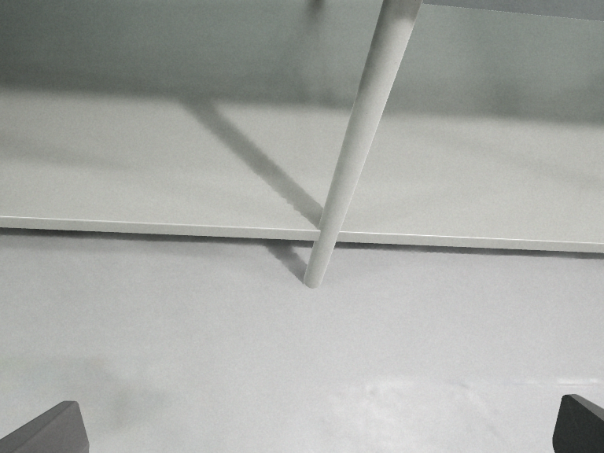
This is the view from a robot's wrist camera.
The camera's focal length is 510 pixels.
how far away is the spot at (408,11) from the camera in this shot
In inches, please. 19.6 in
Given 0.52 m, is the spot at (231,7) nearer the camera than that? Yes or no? No
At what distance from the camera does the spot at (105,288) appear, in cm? 100.4 cm
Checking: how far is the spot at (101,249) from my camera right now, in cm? 104.5 cm
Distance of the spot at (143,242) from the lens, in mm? 1065 mm
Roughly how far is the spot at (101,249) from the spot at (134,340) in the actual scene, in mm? 213 mm
